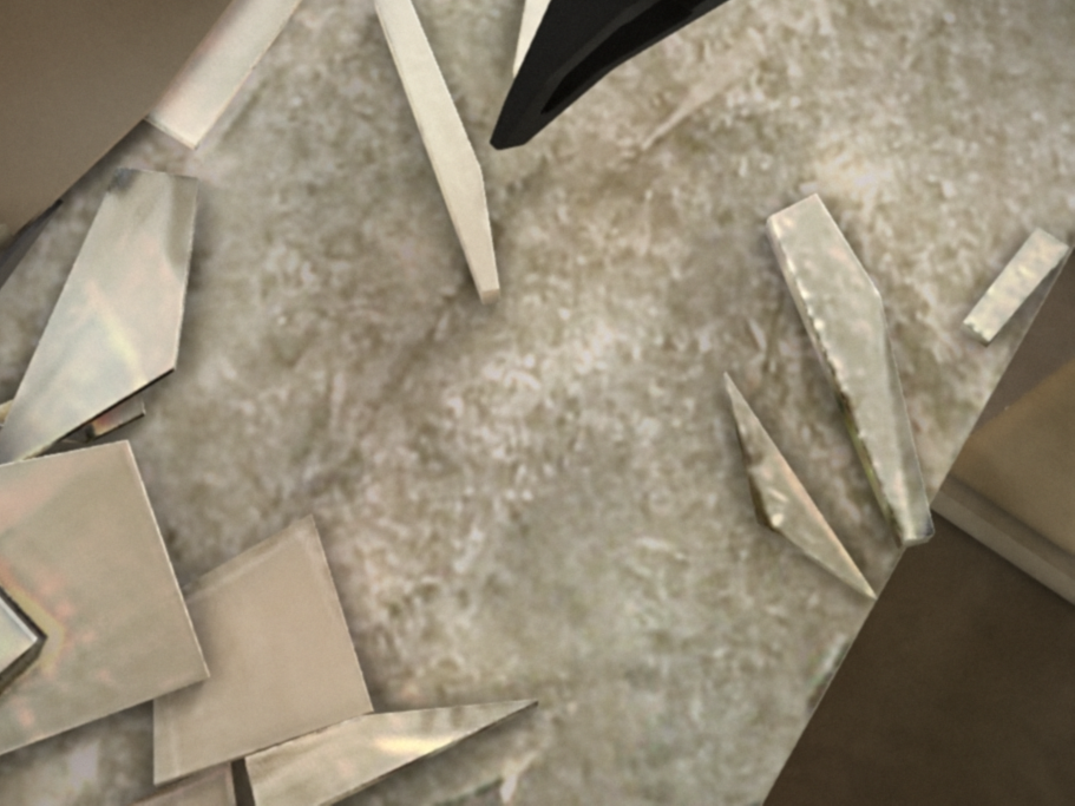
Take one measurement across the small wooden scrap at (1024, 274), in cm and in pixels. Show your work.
Physical span ≈ 4.5 cm
Endpoints: (974, 338), (1054, 237)
Span in pixels = √((1054 − 974)² + (338 − 237)²) = 129 px
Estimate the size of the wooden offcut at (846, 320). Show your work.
Physical span ≈ 12.0 cm
Endpoints: (797, 203), (934, 531)
Span in pixels = √((934 − 797)² + (531 − 203)²) = 355 px
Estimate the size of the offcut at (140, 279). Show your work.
Physical span ≈ 9.8 cm
Endpoints: (72, 434), (187, 175)
Span in pixels = √((187 − 72)² + (434 − 175)²) = 283 px
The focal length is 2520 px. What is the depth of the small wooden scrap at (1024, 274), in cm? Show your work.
Distance = focal length × physical span ÷ span in pixels = 2520 × 4.5 ÷ 129 = 87.9 cm
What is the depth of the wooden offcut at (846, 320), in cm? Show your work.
Distance = focal length × physical span ÷ span in pixels = 2520 × 12.0 ÷ 355 = 85.2 cm
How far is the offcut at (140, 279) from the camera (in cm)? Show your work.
Distance = focal length × physical span ÷ span in pixels = 2520 × 9.8 ÷ 283 = 87.3 cm
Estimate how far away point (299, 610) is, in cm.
82.3
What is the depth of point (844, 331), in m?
0.84
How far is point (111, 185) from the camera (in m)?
0.86
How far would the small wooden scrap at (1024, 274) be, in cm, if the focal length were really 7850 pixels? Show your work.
Distance = focal length × physical span ÷ span in pixels = 7850 × 4.5 ÷ 129 = 273.8 cm
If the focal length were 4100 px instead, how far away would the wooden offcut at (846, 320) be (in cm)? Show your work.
Distance = focal length × physical span ÷ span in pixels = 4100 × 12.0 ÷ 355 = 138.6 cm
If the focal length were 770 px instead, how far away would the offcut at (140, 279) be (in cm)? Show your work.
Distance = focal length × physical span ÷ span in pixels = 770 × 9.8 ÷ 283 = 26.7 cm
